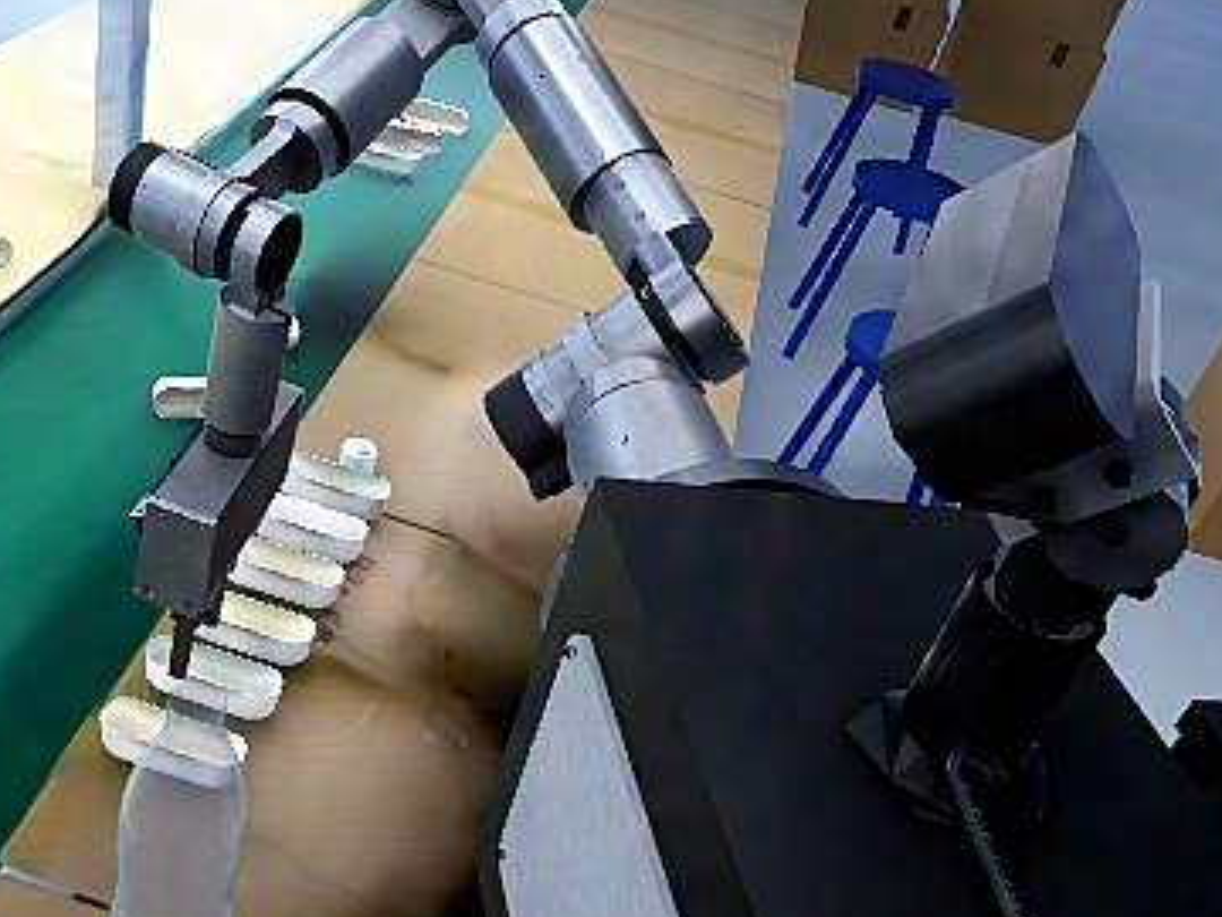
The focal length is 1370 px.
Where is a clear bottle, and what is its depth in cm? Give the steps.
Location: (171, 826)
Edges: (119, 846), (240, 858)
Size in pixels = √((240 − 119)² + (858 − 846)²) = 122 px
Physical size ≈ 6.8 cm
Depth = focal length × physical size / size in pixels = 1370 × 6.8 / 122 = 76.4 cm
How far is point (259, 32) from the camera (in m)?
2.315
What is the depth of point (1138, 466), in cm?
33.5
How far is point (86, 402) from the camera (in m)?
1.417
